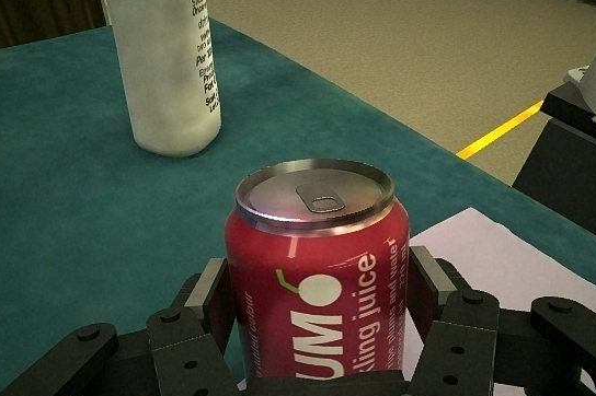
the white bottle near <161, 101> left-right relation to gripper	left
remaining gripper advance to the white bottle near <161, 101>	15.5 cm
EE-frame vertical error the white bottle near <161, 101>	up: 5.6 cm
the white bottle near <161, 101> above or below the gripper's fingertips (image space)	above
